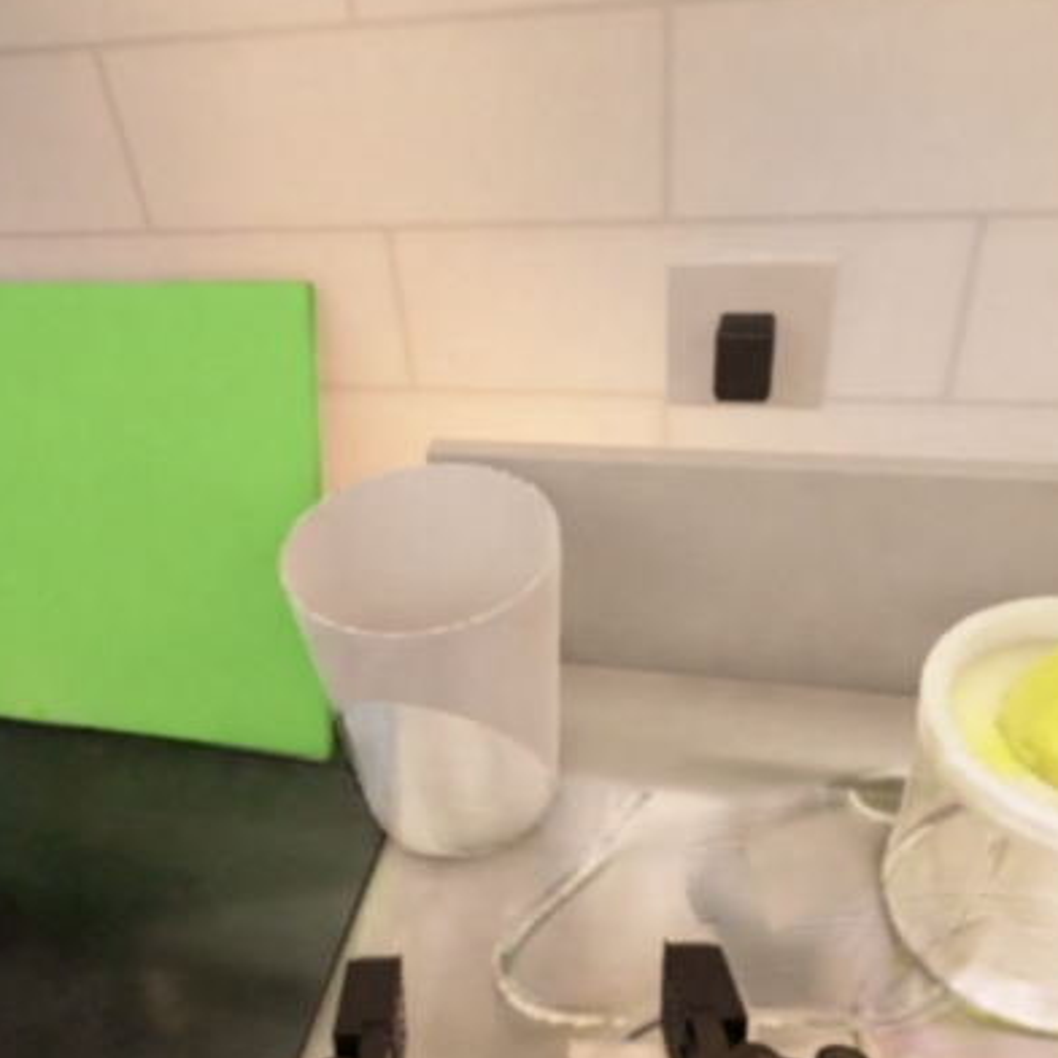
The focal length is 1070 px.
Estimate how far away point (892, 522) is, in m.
0.610
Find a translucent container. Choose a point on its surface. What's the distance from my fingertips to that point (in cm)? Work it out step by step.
Where the fingertips would meet: pixel (532, 986), depth ≈ 17.1 cm
Translucent container: pixel (406, 616), depth ≈ 67.6 cm
Forward = object depth − fingertip depth = 67.6 − 17.1 = 50.5 cm
Right of the fingertips ≈ -4.0 cm
Down from the fingertips ≈ -6.7 cm
Total distance = √(forward² + right² + down²) = √(50.5² + (-4.0)² + (-6.7)²) = 51.1 cm
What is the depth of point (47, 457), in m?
0.704
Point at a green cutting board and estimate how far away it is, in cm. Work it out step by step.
Pixel: (25, 473)
Edges: (55, 283), (58, 722)
Span in the image = √((58 − 55)² + (722 − 283)²) = 439 px
True span ≈ 29.9 cm
Distance = focal length × true span ÷ span in the image = 1070 × 29.9 ÷ 439 = 72.9 cm
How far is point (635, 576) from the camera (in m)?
0.686
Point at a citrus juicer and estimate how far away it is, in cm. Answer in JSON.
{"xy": [1026, 684], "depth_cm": 48.6}
